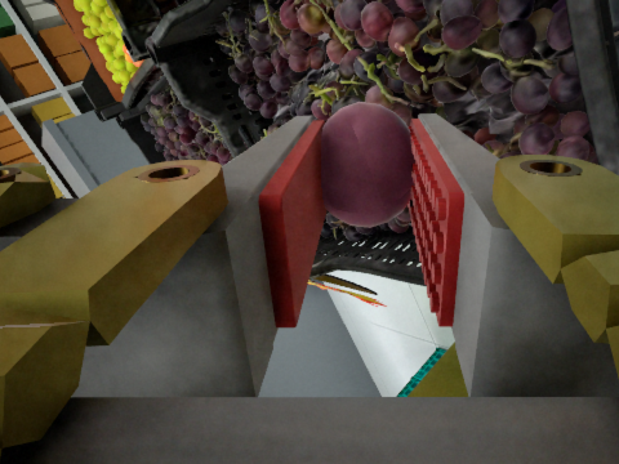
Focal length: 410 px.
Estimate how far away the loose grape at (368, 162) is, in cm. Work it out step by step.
Actual span ≈ 2.8 cm
Endpoints: (368, 103), (368, 226)
Span in pixels = 226 − 103 = 123 px
Depth = focal length × actual span / span in pixels = 410 × 2.8 / 123 = 9.3 cm
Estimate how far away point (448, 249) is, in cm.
5.5
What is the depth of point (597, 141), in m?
0.245
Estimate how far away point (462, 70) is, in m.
0.312
